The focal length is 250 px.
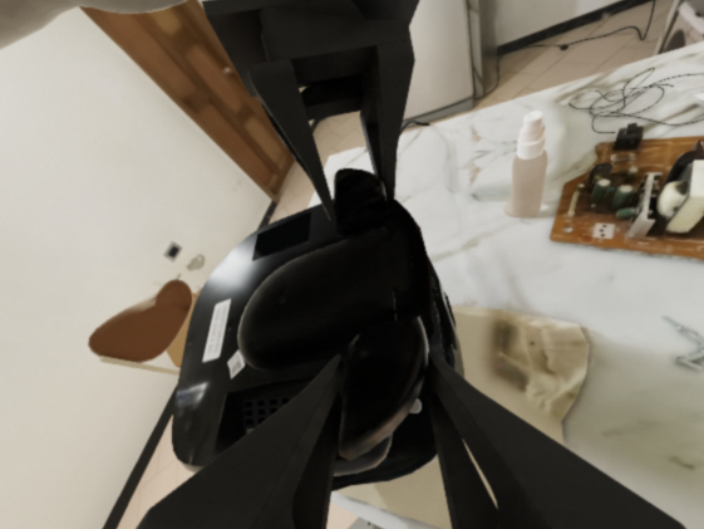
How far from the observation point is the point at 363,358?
0.314 feet

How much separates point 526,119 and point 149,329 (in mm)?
1508

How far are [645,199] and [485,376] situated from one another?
0.750ft

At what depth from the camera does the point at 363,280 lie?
129 mm

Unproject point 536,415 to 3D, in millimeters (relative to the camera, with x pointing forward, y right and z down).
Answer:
(201, 161, 131)

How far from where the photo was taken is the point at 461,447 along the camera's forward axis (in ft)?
0.261

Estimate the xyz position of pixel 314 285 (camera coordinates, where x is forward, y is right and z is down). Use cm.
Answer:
(14.3, -2.0, 1.3)

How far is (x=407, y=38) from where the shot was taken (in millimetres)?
123

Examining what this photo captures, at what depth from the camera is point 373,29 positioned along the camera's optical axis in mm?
124

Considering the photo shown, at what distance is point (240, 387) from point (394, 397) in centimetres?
9.5

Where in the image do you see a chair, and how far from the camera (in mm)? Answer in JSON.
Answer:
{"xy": [149, 332], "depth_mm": 1190}

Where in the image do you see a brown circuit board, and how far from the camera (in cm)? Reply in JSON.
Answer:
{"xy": [673, 211], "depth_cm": 20.5}

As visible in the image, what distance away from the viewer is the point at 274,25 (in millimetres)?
117

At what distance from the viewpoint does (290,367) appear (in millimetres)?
131

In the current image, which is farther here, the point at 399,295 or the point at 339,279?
the point at 339,279

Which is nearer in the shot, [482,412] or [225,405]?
[482,412]

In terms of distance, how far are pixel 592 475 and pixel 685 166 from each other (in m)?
0.349

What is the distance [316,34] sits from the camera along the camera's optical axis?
0.121 m

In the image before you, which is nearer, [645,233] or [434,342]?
[434,342]

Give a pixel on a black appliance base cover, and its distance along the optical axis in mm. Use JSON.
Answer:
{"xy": [286, 267], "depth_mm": 167}

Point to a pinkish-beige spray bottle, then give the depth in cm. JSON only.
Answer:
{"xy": [523, 189], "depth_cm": 26.7}
